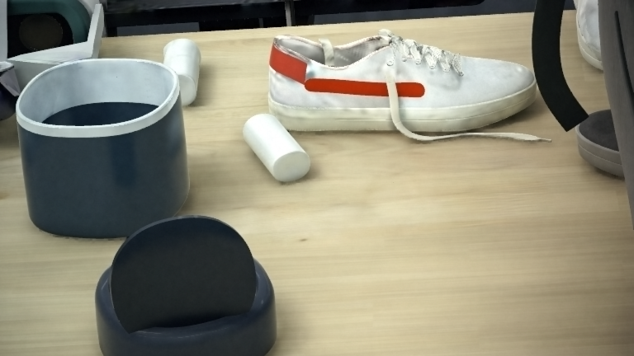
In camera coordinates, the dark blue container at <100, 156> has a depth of 183 centimetres.
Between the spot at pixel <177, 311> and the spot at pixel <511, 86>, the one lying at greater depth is the spot at pixel <511, 86>.
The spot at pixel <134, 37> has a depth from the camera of 221 centimetres.
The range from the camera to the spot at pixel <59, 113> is 194 centimetres.
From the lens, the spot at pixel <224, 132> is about 202 centimetres away.
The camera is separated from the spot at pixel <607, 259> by 178 centimetres.
